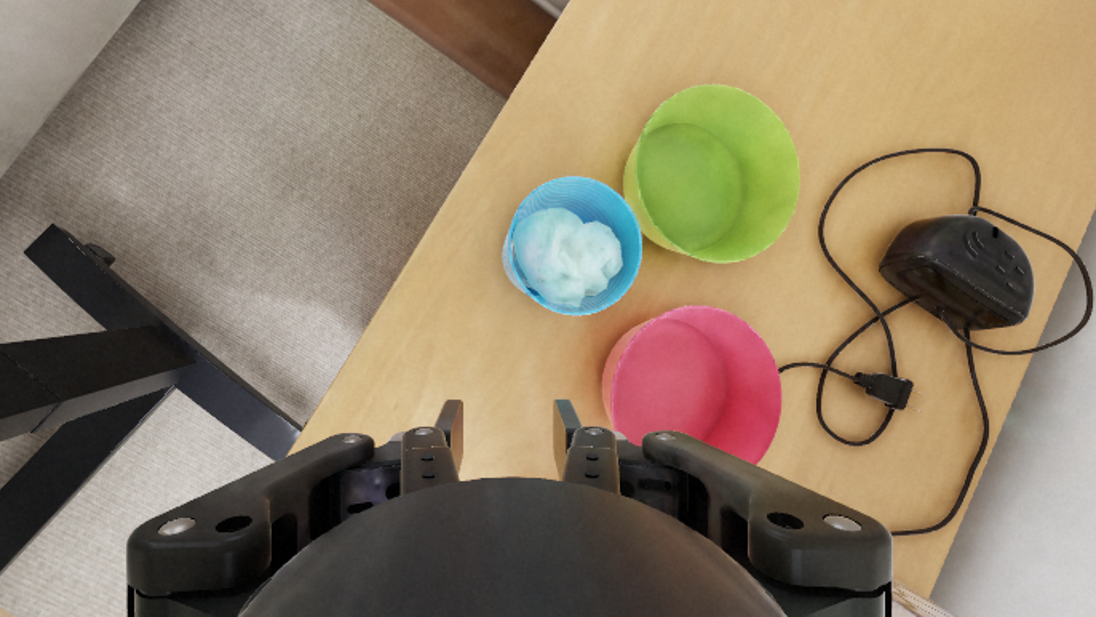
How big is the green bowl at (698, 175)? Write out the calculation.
True size ≈ 11.7 cm
Opposite edges: (677, 252), (755, 96)
Size in the image = sqrt((755 - 677)^2 + (252 - 96)^2) = 174 px
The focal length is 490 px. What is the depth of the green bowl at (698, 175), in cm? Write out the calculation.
Depth = focal length * true size / size in the image = 490 * 11.7 / 174 = 32.9 cm
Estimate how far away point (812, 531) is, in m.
0.085
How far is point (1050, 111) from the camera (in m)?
0.425
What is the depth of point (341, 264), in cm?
102.9
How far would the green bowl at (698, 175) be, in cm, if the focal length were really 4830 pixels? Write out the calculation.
Depth = focal length * true size / size in the image = 4830 * 11.7 / 174 = 324.8 cm
